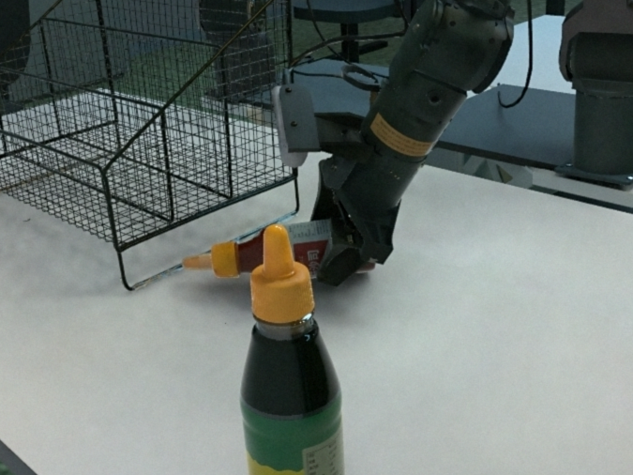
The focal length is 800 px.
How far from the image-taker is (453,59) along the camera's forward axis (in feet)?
1.839

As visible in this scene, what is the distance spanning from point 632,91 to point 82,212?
593 millimetres

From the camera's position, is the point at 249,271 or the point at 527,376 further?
the point at 249,271

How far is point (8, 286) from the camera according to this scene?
29.29 inches

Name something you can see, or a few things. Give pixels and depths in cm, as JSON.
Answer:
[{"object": "sauce bottle", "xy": [298, 365], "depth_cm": 40.8}, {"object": "black wire rack", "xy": [118, 248], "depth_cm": 69.9}]

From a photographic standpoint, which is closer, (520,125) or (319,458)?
(319,458)

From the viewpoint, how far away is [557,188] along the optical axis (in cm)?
87.9

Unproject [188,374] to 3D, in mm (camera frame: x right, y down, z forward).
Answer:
(-96, 102, 602)

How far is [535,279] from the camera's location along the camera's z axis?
2.318 feet

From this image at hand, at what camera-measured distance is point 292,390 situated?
40.9cm

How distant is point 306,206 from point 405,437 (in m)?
0.394

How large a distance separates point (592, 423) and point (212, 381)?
260 mm

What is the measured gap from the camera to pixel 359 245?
0.646 metres

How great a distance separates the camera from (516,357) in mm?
603

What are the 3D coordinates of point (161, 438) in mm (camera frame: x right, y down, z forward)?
(-103, 134, 536)

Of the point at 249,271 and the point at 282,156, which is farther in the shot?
the point at 249,271

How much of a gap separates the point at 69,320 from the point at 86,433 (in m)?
0.161

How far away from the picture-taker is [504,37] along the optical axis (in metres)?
0.562
